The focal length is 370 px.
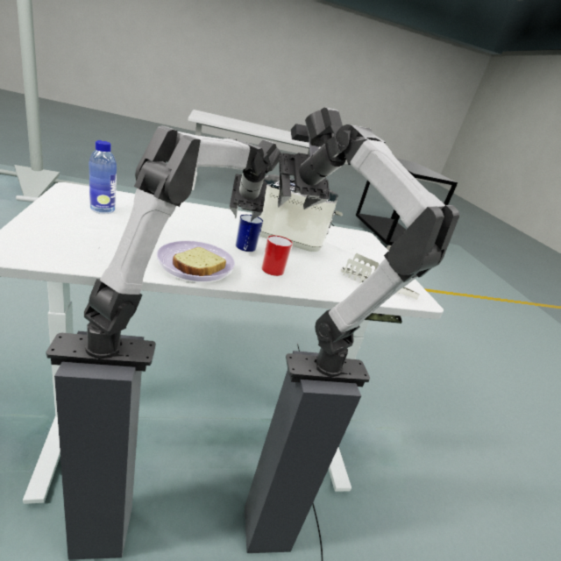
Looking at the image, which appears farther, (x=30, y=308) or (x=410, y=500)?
(x=30, y=308)

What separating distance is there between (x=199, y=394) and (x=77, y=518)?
2.369 ft

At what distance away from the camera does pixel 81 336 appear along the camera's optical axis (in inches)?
31.32

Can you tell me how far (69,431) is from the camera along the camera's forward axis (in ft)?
2.603

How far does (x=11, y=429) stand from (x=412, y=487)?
4.935ft

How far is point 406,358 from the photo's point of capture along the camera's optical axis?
2.250 m

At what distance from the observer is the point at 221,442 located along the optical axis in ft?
4.805

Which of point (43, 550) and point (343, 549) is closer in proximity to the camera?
point (43, 550)

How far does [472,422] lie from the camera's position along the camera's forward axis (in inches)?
74.34

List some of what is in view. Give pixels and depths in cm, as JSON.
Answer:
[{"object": "bread slice", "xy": [192, 261], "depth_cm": 94.9}, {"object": "red mug", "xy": [274, 252], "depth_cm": 100.7}, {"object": "silver metal utensil", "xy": [350, 271], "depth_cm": 113.3}, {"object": "blue mug", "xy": [249, 234], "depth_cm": 107.6}, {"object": "blue drink bottle", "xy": [97, 195], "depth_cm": 110.9}, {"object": "purple plate", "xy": [165, 263], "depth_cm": 95.4}]

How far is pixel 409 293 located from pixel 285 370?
3.177ft

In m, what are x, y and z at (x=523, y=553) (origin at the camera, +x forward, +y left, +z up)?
(1.351, -0.877, -0.984)

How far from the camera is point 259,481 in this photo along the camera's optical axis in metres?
1.106

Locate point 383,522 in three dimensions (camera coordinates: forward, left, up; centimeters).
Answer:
(133.1, -36.6, -86.1)

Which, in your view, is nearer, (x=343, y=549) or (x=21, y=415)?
(x=343, y=549)

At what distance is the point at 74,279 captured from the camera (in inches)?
32.99

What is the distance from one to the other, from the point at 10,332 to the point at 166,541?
1.194 metres

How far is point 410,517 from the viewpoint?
4.501 ft
